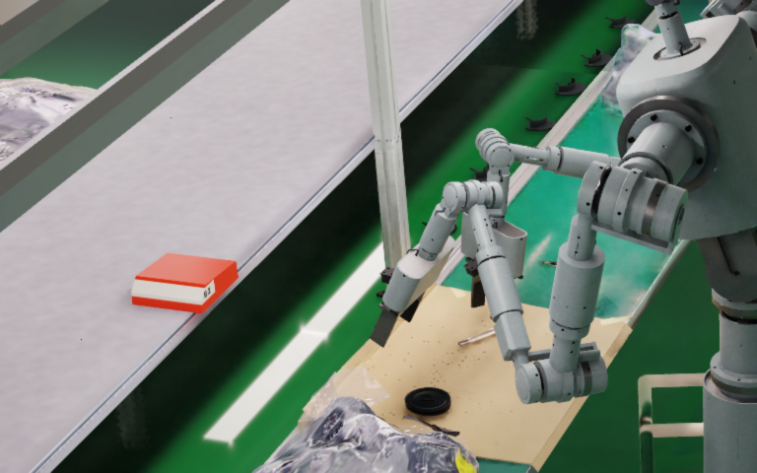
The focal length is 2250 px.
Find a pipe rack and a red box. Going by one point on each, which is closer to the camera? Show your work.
Pipe rack: at (681, 431), depth: about 468.2 cm
Red box: at (195, 276), depth: about 367.9 cm
Comparison: 367.9 < 468.2
Answer: red box
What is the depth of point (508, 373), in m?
4.184
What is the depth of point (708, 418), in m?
3.936
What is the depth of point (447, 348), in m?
4.280
